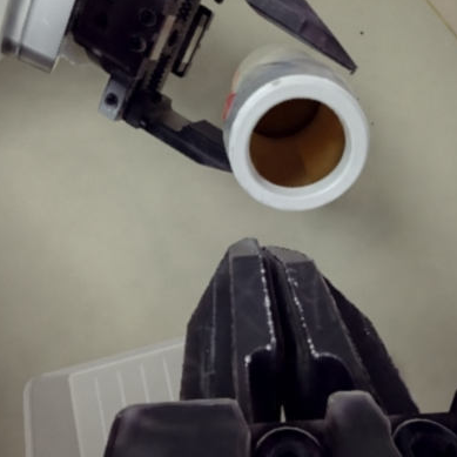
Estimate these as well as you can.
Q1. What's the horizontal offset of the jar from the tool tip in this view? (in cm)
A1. It comes to 3.6 cm to the right.

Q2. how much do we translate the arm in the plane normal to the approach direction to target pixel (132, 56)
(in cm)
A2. 4.4 cm to the left and 4.5 cm up, then it's aligned.

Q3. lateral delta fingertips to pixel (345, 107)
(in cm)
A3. For pixel (345, 107): 2.9 cm to the right.

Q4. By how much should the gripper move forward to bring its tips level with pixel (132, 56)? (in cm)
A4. 7.7 cm in the pointing direction.

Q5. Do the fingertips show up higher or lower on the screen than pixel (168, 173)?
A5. In the picture, the fingertips appear lower than pixel (168, 173).

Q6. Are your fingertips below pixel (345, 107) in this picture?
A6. Yes.

